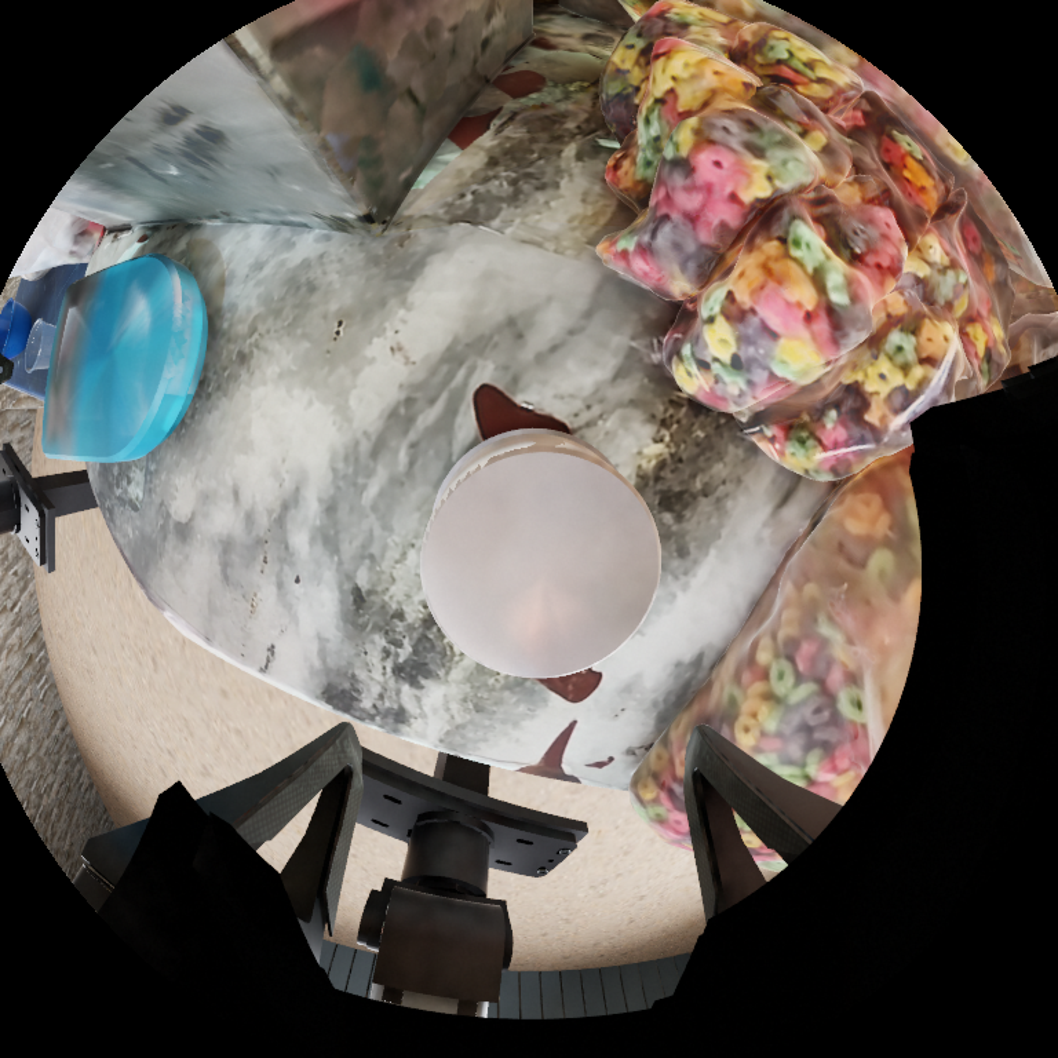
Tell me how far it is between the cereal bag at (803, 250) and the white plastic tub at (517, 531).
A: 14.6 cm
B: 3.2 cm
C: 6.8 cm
A
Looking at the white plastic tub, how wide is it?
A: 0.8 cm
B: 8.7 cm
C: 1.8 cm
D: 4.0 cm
B
